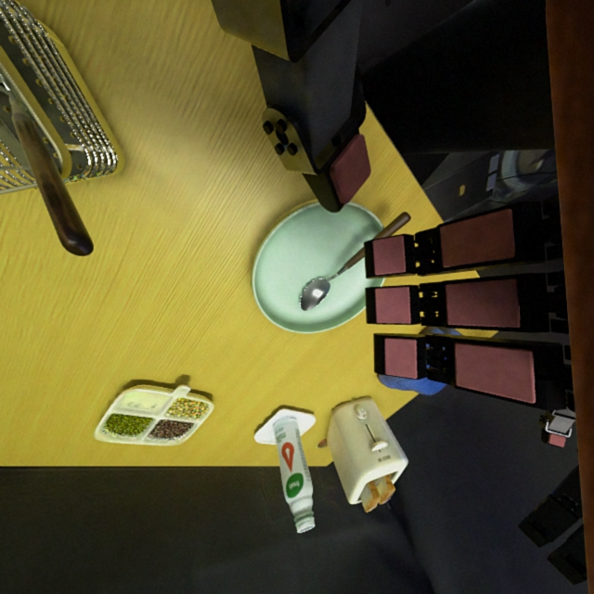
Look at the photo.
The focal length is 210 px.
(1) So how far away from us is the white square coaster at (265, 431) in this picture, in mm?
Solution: Looks like 542 mm.
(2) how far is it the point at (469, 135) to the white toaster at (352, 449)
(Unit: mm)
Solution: Roughly 624 mm.
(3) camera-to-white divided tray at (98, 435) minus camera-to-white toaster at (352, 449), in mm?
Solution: I'd say -120 mm.
